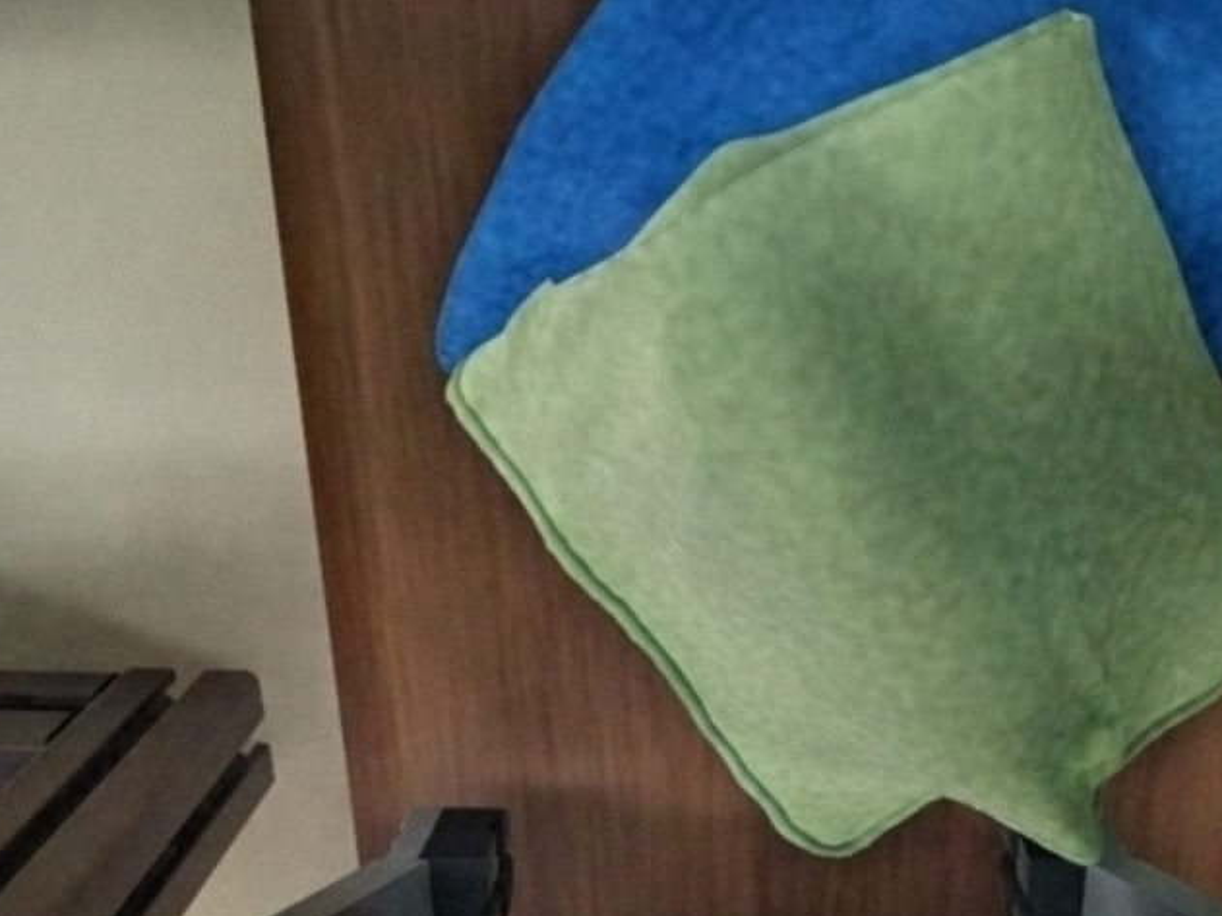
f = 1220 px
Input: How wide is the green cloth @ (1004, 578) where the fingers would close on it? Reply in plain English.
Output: Something like 3.3 inches.
